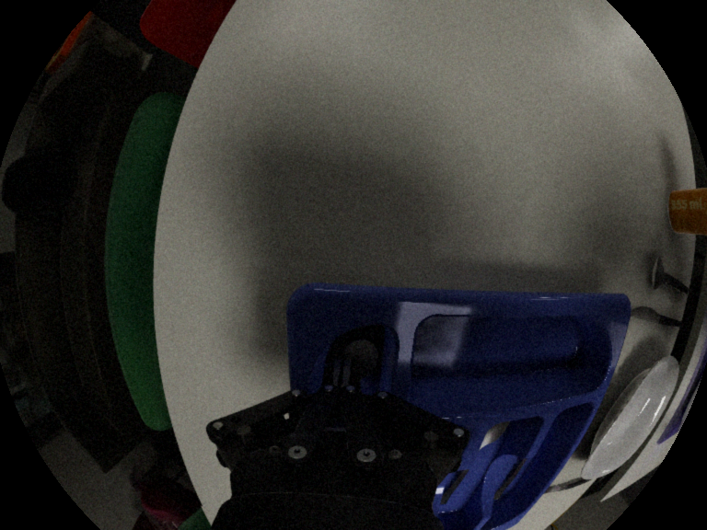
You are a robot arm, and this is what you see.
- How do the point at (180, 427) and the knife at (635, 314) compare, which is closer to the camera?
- The knife at (635, 314)
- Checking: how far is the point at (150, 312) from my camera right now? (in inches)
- 10.1 in
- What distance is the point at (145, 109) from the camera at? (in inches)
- 6.7 in
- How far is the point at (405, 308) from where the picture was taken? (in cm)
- 13.6 cm
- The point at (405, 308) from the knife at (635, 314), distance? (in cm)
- 29.8 cm
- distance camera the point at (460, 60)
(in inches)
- 6.0 in
